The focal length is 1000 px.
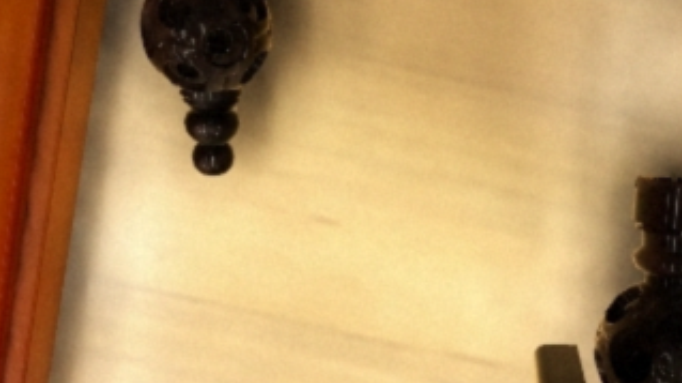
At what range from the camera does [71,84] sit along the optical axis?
179mm

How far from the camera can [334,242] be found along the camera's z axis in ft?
0.629

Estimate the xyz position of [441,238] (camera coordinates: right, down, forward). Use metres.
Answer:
(0.019, 0.009, 0.189)

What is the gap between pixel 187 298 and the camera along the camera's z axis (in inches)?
7.83

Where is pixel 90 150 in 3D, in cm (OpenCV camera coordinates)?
(-4.6, -0.8, 19.4)

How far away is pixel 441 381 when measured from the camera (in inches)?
7.71

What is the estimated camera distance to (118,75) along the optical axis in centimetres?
19.0

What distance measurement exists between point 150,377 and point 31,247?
37 mm

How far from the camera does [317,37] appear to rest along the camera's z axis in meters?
0.183

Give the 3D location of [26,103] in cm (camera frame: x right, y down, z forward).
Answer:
(-5.2, -1.5, 17.5)

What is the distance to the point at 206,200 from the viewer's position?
0.193 m

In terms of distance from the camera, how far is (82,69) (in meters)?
0.182

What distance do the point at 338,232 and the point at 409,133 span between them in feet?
0.077

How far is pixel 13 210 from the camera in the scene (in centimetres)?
18.0

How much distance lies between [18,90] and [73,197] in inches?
1.07

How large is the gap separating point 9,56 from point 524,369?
0.356 feet
